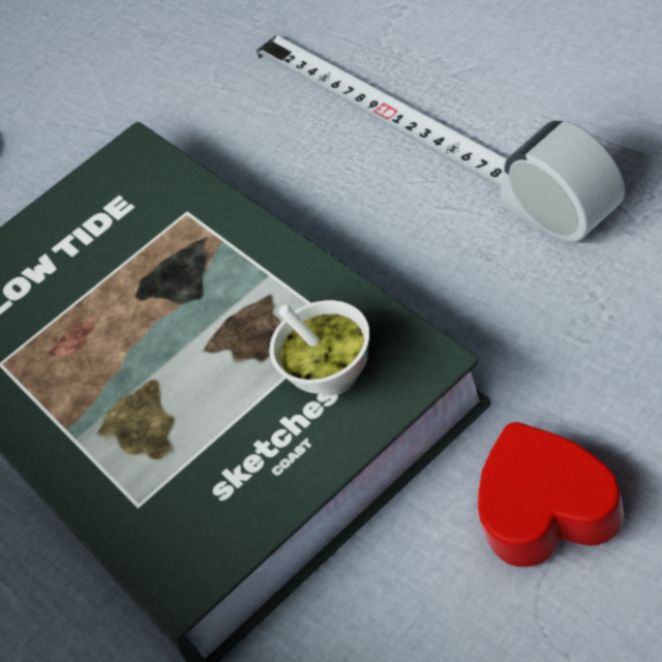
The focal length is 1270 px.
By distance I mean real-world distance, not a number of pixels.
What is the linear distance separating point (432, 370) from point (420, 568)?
0.257 feet

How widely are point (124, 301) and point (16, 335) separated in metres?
0.05

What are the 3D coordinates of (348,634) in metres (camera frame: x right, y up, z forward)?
(0.007, -0.116, 0.487)

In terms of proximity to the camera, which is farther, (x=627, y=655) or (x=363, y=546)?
(x=363, y=546)

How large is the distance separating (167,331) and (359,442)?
113 millimetres

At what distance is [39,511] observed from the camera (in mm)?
561

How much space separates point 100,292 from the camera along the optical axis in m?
0.59

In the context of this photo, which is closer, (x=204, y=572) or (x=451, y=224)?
(x=204, y=572)

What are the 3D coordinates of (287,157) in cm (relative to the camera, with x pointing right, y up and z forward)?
(-2.3, 9.0, 66.1)

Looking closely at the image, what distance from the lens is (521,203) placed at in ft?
1.91

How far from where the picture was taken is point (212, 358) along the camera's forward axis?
546 millimetres

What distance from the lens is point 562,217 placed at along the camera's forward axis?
22.12 inches

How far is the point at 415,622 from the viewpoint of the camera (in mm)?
483

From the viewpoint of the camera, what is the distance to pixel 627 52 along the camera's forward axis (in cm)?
64.4

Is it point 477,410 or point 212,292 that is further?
point 212,292

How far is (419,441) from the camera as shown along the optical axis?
518 mm

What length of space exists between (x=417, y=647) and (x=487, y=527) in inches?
2.05
